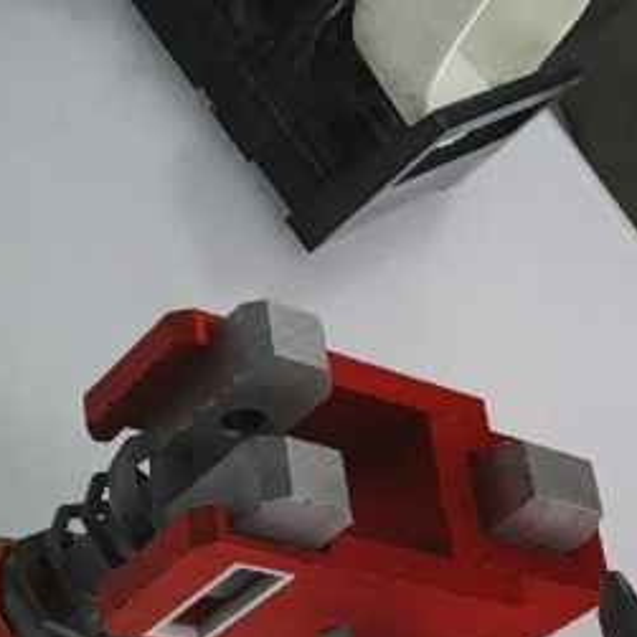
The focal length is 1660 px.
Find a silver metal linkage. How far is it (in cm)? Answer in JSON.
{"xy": [282, 475], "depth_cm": 24.0}
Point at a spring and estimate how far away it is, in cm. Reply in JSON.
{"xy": [130, 455], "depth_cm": 26.7}
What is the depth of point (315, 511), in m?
0.243
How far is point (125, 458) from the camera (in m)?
0.266
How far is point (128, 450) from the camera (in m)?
0.267
